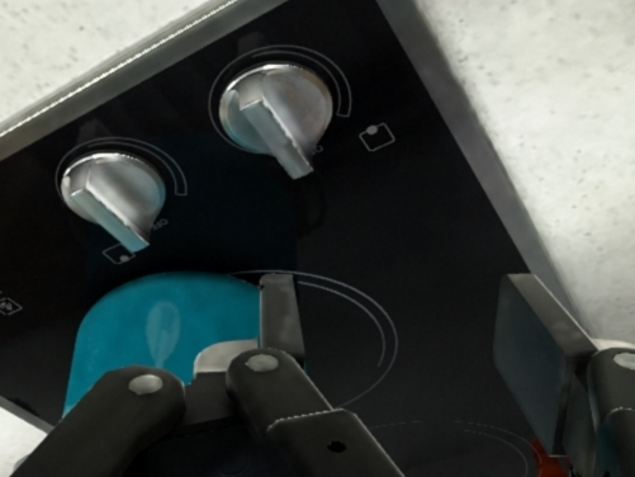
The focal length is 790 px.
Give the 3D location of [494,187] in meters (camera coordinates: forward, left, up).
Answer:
(0.332, -0.072, 0.021)

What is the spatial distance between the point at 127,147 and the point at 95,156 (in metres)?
0.012

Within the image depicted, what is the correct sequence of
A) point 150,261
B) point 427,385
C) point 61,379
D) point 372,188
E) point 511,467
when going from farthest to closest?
point 511,467
point 427,385
point 61,379
point 150,261
point 372,188

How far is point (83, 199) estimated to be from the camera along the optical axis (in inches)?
11.37

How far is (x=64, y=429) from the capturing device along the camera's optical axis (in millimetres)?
106

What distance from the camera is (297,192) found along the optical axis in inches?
12.76

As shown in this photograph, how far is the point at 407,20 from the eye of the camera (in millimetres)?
269

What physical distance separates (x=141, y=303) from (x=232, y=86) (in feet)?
0.355

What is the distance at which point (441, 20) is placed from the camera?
0.904ft

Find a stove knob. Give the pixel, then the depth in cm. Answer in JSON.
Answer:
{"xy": [91, 192], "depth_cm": 28.7}

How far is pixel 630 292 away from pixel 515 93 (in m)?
0.152

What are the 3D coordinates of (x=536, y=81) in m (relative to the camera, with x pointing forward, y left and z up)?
(0.299, -0.080, 0.057)

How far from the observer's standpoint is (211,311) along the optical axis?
32.9cm

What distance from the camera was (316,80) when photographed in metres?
0.278

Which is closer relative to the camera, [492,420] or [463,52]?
[463,52]

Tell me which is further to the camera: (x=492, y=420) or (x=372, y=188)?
(x=492, y=420)

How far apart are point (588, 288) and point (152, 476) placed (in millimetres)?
321

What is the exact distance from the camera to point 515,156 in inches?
12.85
